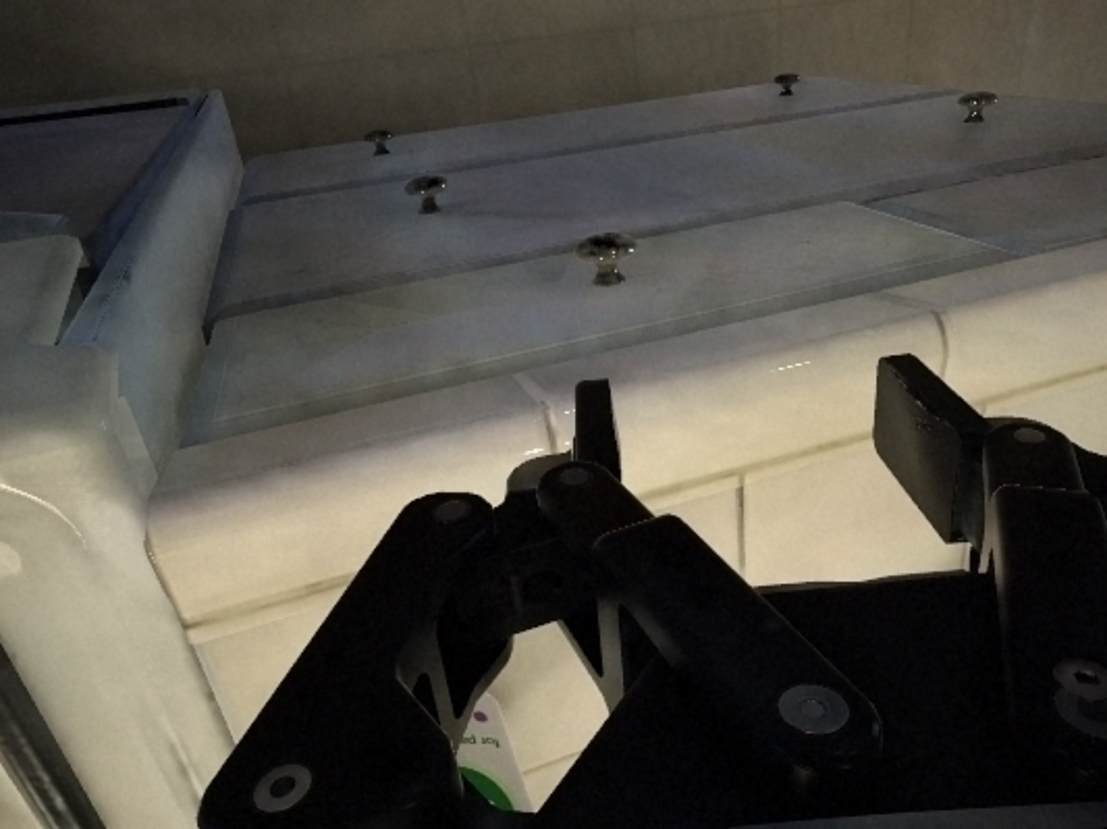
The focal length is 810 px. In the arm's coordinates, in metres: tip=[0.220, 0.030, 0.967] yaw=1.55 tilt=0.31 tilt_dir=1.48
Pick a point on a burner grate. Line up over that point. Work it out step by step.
Burner grate: pixel (59, 800)
Going straight down, the gripper lands at: (356, 92)
Gap right in the picture ≈ -0.193 m
Gap up in the picture ≈ -0.134 m
Picture right, in the arm's axes = (cos(yaw), sin(yaw)) = (cos(1.55), sin(1.55)) = (0.021, 1.000)
Picture up, in the arm's axes = (-sin(yaw), cos(yaw)) = (-1.000, 0.021)
Move = gap right × picture right + gap up × picture up = -0.193 × (0.021, 1.000) + (-0.134) × (-1.000, 0.021) = (0.130, -0.196) m
Target = tip + move = (0.220, 0.030) + (0.130, -0.196) = (0.350, -0.166) m
Distance to move = √(0.130² + (-0.196)²) = 0.235 m
Lined up already (within 0.02 m)? 0.235 ≥ 0.02, so no
